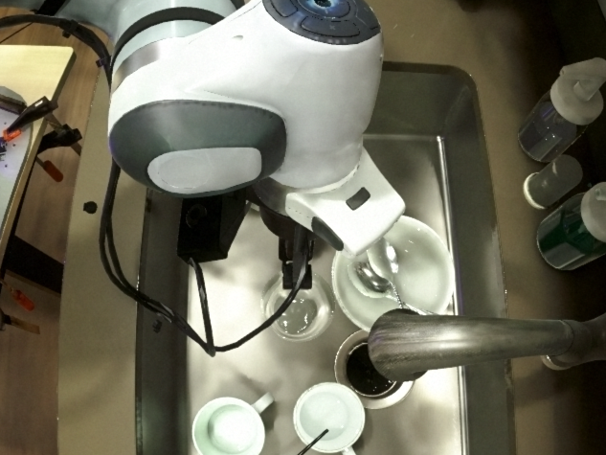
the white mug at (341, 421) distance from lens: 57 cm.
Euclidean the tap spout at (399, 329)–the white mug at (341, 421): 31 cm.
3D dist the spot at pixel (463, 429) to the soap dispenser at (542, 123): 42 cm.
